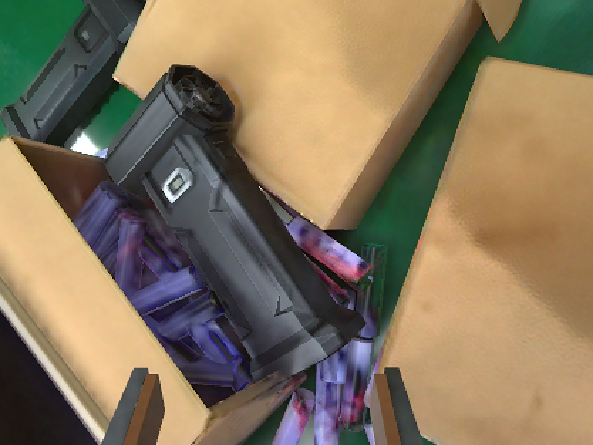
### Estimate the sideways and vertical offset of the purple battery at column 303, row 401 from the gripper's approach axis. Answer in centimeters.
right 1.4 and down 12.2

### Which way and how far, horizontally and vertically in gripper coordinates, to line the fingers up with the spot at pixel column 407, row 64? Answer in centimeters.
right 6.0 and up 5.7

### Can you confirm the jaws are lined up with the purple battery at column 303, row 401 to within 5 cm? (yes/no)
No.

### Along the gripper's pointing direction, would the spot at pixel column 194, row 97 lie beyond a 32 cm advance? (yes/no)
No.

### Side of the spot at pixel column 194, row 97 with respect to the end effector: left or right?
left

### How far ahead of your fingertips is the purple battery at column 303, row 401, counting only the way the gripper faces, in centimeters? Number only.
9.5

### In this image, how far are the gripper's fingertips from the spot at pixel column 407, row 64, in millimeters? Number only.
157

